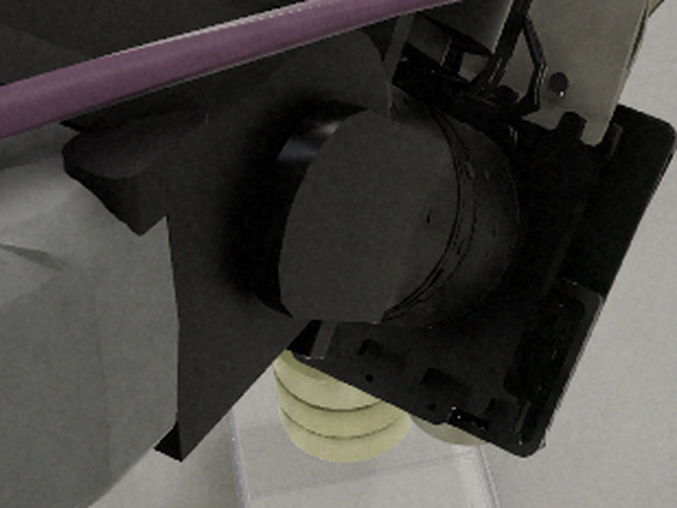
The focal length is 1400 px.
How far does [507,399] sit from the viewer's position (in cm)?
36.8

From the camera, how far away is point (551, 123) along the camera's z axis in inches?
14.62

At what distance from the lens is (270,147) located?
20.9cm

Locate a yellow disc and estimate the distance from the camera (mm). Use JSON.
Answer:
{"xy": [402, 425], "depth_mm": 582}

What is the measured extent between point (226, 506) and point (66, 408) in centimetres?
46.5

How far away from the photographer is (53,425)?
0.185 metres

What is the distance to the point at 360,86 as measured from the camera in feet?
0.754

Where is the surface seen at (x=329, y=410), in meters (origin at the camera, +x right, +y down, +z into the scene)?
(-0.004, 0.063, 0.558)

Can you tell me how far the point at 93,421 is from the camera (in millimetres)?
191

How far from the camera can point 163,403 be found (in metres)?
0.206

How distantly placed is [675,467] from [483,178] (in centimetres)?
35.0

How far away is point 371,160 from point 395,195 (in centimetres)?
1.7

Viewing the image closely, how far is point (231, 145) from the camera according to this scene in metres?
0.198

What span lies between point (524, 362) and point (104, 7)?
20.3 cm

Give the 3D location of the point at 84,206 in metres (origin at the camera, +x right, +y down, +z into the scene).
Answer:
(-0.031, -0.006, 0.179)
